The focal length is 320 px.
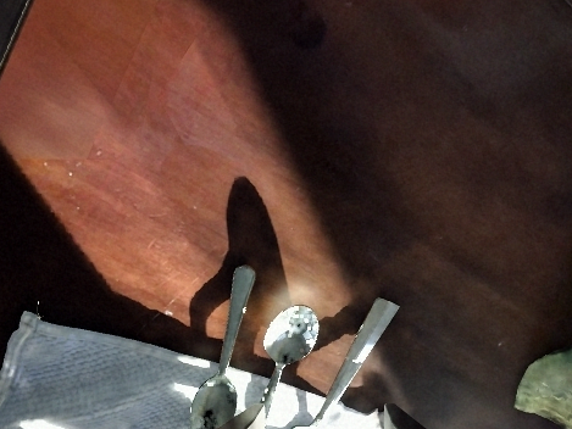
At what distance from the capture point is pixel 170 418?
10.20 inches

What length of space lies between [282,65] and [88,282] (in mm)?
181

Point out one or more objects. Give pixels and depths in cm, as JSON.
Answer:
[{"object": "fork", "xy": [357, 352], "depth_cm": 22.9}, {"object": "small spoon", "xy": [217, 410], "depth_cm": 25.1}]

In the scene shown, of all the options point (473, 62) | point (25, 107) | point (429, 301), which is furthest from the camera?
point (429, 301)

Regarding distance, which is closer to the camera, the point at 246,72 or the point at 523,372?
the point at 246,72

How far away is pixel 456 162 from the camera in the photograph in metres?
0.183

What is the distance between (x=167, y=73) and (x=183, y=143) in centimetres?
3.7

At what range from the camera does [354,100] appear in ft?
0.579

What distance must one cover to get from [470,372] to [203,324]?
0.675 feet

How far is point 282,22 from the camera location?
167mm

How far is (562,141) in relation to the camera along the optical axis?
172mm

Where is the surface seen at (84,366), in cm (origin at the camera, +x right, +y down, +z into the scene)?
(-13.0, 10.1, 24.6)

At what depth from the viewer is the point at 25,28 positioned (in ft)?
0.592

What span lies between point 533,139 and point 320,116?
13.4 cm

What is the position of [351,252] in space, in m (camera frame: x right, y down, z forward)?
(0.046, 0.025, 0.209)

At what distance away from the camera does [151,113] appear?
0.621ft

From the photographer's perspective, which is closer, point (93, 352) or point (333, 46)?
point (333, 46)

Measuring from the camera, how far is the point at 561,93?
0.163 meters
